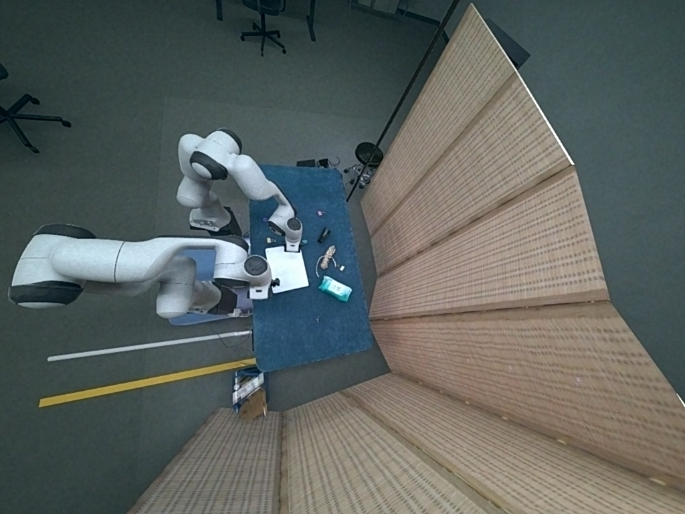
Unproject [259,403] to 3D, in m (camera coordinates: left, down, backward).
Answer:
(0.623, 1.094, -1.508)

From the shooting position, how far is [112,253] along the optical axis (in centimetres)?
49.4

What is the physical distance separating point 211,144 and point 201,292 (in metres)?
0.628

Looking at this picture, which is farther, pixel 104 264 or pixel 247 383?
pixel 247 383

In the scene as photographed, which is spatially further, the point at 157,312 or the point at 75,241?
the point at 157,312

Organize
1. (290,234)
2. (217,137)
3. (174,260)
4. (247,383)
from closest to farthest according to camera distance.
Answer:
1. (217,137)
2. (174,260)
3. (290,234)
4. (247,383)

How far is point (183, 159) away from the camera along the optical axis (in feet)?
2.538

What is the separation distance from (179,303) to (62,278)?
325mm

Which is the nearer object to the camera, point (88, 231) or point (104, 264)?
point (104, 264)

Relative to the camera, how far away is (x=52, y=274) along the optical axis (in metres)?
0.473

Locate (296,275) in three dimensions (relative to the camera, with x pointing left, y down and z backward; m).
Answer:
(0.301, 0.119, -1.306)

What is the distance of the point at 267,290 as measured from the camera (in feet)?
2.543

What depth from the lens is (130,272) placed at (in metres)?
0.514

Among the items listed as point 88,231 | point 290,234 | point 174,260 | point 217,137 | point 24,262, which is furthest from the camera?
point 290,234

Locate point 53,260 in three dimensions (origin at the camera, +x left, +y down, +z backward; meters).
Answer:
(0.645, 0.008, -0.450)

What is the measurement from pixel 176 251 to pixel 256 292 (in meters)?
0.277

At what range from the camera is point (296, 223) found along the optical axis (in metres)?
1.009

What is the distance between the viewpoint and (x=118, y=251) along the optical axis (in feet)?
1.647

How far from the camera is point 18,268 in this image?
1.529 ft

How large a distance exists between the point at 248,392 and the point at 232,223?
4.021 feet

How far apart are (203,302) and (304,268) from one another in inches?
22.64

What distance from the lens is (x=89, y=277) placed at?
485mm

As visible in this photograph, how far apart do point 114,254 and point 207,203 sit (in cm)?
60.6
